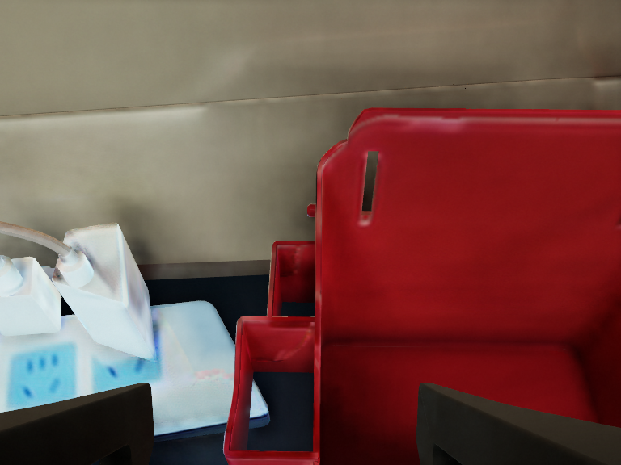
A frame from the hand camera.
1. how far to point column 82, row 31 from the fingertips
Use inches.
roughly 7.0in
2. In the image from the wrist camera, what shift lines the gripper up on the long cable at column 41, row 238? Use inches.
Move 3.9in to the left and 0.7in up.
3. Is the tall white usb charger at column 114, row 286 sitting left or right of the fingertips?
For the tall white usb charger at column 114, row 286, it's left.
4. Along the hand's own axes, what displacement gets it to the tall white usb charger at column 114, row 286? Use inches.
The hand-frame displacement from the fingertips to the tall white usb charger at column 114, row 286 is 3.2in to the left, 0.4in down and 4.8in forward.
